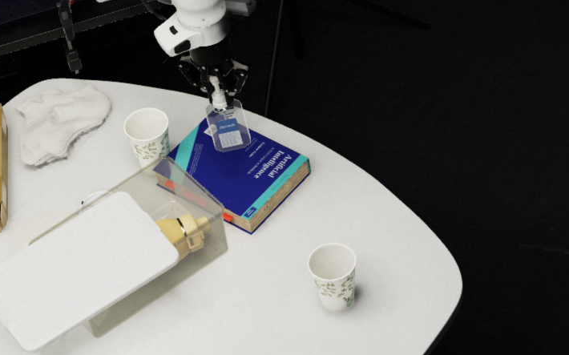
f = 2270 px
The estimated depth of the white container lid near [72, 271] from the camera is 407 cm.
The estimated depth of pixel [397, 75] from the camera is 548 cm.
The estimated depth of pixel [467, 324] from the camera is 494 cm.
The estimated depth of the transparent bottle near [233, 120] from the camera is 415 cm.
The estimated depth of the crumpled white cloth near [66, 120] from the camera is 447 cm.
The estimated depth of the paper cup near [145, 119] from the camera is 435 cm.
